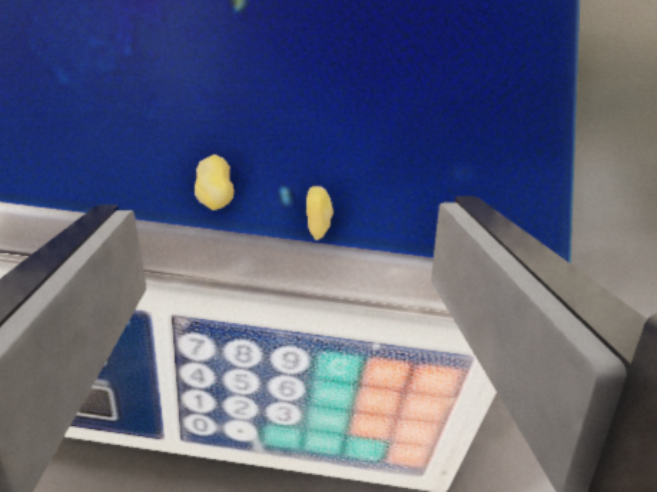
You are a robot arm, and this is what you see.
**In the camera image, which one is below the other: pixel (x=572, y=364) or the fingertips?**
pixel (x=572, y=364)

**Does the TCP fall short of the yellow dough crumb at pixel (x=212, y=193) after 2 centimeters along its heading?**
yes

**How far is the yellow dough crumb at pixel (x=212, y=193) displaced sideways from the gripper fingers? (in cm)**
left 2.1 centimeters

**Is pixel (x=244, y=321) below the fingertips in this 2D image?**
yes

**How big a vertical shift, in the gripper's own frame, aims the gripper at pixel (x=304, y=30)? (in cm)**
up 4.0 centimeters

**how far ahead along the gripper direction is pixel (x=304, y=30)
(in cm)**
7.1 centimeters

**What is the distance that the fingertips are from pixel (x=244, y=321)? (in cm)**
7.5 centimeters

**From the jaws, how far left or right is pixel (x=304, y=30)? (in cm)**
right 0.5 centimeters

